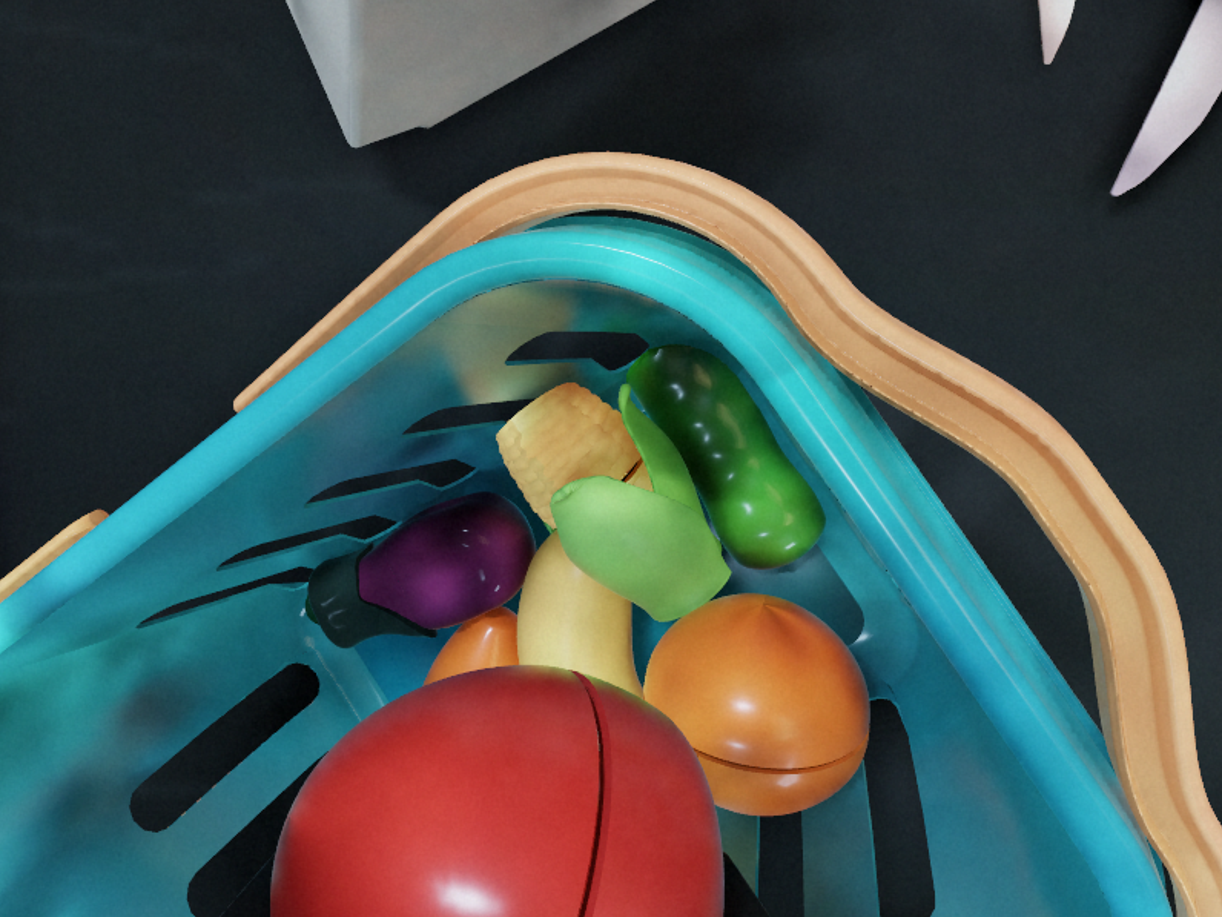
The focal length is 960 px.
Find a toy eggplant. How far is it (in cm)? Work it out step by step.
Location: (387, 587)
Edge pixels: (320, 628), (529, 524)
Apparent size = √((529 − 320)² + (628 − 524)²) = 233 px
True size ≈ 7.3 cm
Depth = focal length × true size ÷ apparent size = 960 × 7.3 ÷ 233 = 30.1 cm
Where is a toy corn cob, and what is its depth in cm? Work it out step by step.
Location: (624, 535)
Edge pixels: (542, 394), (699, 606)
Apparent size = √((699 − 542)² + (606 − 394)²) = 264 px
True size ≈ 7.2 cm
Depth = focal length × true size ÷ apparent size = 960 × 7.2 ÷ 264 = 26.2 cm
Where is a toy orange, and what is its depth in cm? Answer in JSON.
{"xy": [783, 722], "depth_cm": 22.8}
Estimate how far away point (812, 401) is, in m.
0.142
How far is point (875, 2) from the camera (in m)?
0.253
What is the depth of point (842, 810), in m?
0.245
